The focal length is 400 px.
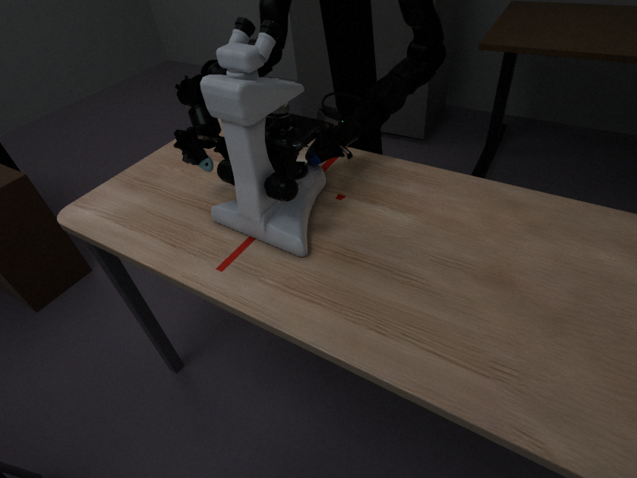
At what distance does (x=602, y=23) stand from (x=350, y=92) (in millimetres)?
1520

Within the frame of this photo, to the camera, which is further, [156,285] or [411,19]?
[156,285]

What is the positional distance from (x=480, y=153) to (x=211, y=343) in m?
1.87

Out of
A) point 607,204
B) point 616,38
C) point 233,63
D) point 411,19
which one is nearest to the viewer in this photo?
point 233,63

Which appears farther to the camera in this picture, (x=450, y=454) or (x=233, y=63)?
(x=450, y=454)

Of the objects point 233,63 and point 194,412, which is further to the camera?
point 194,412

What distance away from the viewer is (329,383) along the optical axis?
143.1 centimetres

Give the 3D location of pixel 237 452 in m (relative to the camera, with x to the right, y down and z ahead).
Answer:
(-0.257, 0.676, 1.294)

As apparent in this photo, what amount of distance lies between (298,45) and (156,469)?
2344mm

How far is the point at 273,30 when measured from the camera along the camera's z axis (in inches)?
27.03

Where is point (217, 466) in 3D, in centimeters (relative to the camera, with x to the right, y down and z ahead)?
(-31.3, 70.4, 127.0)

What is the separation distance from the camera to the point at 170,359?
1.47m

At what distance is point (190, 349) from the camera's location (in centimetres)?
159.9

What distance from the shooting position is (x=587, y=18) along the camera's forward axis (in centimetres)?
187.2

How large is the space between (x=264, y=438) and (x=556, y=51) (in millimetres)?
1851

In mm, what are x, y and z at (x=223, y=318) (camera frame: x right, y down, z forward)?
(-392, 330, 1692)

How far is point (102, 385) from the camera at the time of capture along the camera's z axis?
152.2cm

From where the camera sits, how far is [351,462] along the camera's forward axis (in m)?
1.23

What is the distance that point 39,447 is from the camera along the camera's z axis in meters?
1.38

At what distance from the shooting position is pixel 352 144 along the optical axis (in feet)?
4.04

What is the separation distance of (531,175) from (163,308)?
201.8 cm

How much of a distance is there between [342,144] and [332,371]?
86.6cm

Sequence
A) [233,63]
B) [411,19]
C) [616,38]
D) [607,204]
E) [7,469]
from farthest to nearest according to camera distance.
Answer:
1. [607,204]
2. [616,38]
3. [7,469]
4. [411,19]
5. [233,63]
